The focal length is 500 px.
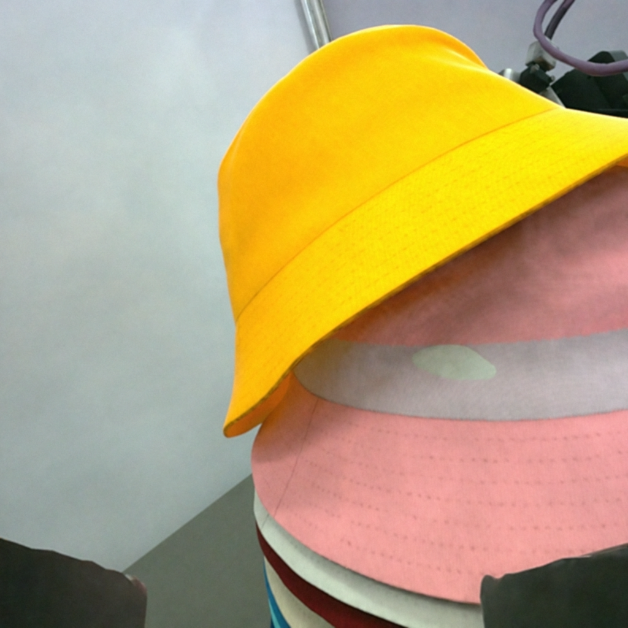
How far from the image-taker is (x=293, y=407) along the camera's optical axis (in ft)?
0.697

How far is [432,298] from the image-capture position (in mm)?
159

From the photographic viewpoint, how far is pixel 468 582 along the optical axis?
5.33 inches

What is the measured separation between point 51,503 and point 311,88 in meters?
0.585

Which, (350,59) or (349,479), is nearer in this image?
(349,479)

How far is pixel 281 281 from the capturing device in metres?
0.183

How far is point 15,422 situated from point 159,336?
20.0 centimetres

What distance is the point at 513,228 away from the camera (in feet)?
0.502

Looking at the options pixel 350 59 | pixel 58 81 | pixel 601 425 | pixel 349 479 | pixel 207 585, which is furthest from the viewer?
pixel 58 81

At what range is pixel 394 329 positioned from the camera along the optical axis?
0.543 ft

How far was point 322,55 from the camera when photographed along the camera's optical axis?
0.193m

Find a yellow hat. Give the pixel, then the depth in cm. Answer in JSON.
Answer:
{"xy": [429, 165], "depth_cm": 16.5}

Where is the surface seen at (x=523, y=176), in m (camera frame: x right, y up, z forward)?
(0.059, 0.039, 0.141)

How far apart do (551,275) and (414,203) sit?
0.151ft

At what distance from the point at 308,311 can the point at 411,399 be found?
44mm

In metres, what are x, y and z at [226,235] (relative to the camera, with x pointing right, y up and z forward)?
(-0.039, 0.035, 0.223)

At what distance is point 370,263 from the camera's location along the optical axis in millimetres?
146

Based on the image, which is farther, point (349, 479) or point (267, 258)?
point (267, 258)
